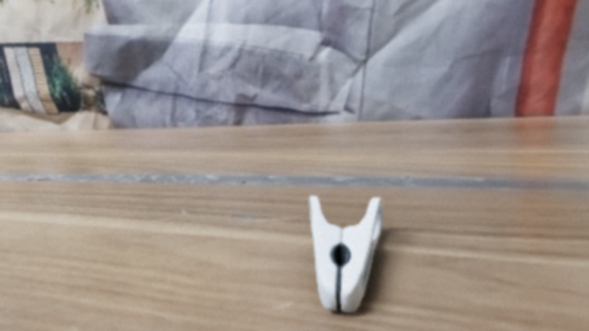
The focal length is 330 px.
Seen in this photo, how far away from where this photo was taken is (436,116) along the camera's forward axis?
47.2 centimetres

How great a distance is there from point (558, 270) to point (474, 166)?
0.14m

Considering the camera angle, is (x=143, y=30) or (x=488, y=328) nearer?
(x=488, y=328)

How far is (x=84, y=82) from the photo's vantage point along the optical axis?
0.53 metres

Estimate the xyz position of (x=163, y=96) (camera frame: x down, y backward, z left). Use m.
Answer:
(-0.119, -0.544, 0.225)

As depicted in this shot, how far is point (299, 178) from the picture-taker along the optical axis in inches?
10.11

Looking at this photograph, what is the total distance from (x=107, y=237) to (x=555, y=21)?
0.52 meters

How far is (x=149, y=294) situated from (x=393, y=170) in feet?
0.64

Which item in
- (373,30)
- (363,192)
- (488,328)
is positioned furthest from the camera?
(373,30)

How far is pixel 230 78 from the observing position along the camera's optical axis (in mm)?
502

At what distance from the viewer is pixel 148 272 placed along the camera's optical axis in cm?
14.2

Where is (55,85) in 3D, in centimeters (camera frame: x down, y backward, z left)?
(-14.3, -54.8, 42.6)

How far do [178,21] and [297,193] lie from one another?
1.396 feet

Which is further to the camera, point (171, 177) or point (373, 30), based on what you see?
point (373, 30)

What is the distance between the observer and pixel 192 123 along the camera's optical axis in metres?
0.54

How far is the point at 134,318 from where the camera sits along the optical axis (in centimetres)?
11.6

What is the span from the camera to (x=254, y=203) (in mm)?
214
